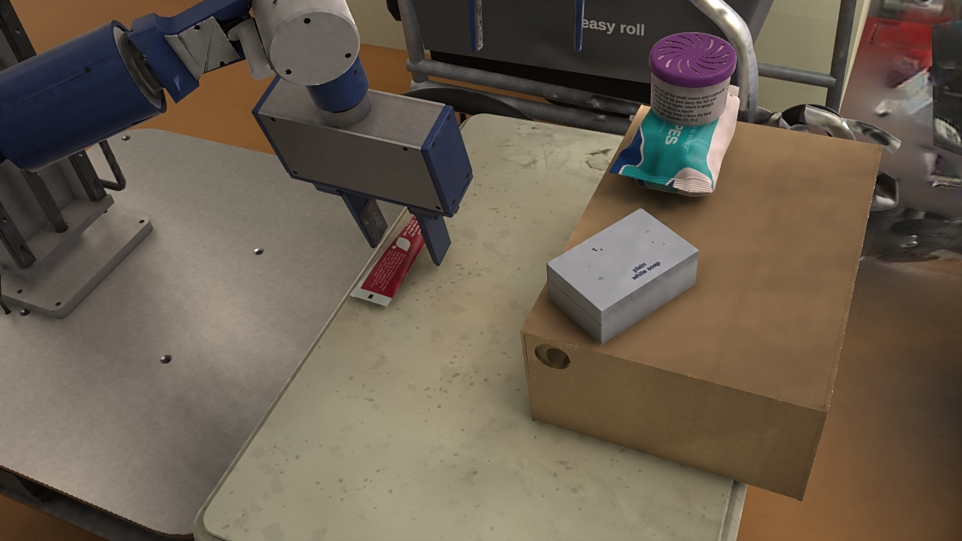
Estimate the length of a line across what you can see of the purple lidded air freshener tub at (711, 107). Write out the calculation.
Actual span ≈ 5.5 cm
Opposite edges: (650, 98), (725, 102)
Span in the image = √((725 - 650)² + (102 - 98)²) = 75 px
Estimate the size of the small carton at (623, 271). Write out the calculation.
Actual span ≈ 9.4 cm
Opposite edges: (563, 310), (679, 236)
Span in the image = √((679 - 563)² + (310 - 236)²) = 138 px
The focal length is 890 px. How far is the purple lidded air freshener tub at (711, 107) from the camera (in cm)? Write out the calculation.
Depth = focal length × actual span / span in the image = 890 × 5.5 / 75 = 65.3 cm
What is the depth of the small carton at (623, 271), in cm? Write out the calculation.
Depth = focal length × actual span / span in the image = 890 × 9.4 / 138 = 60.6 cm
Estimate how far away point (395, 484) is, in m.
0.656
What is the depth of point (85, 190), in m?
1.066
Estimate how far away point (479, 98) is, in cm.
118.3
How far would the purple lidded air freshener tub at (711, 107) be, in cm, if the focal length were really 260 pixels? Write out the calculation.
Depth = focal length × actual span / span in the image = 260 × 5.5 / 75 = 19.1 cm
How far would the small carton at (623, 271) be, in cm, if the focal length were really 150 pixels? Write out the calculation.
Depth = focal length × actual span / span in the image = 150 × 9.4 / 138 = 10.2 cm
